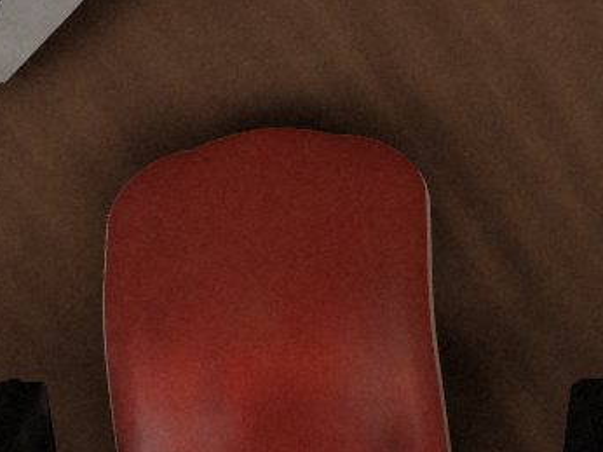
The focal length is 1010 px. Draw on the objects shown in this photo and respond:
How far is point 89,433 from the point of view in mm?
116

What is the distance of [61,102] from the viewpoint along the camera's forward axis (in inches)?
3.81

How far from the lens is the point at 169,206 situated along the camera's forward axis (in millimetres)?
84

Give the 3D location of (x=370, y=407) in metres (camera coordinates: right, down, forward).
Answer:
(0.005, 0.014, 0.080)

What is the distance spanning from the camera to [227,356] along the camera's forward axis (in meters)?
0.080

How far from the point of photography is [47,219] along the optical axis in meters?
0.103

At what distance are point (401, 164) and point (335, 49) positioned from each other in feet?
0.051

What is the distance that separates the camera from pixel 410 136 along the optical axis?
3.85 inches

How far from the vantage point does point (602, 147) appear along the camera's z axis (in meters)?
0.098

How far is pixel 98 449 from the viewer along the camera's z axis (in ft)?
0.385

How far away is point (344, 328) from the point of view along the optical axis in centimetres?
8.0

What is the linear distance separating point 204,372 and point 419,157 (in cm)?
3.2

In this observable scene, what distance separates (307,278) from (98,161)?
0.030m

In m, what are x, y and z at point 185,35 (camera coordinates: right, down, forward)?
(-0.011, -0.018, 0.093)

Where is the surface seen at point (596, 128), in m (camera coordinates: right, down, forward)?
(0.029, -0.009, 0.097)
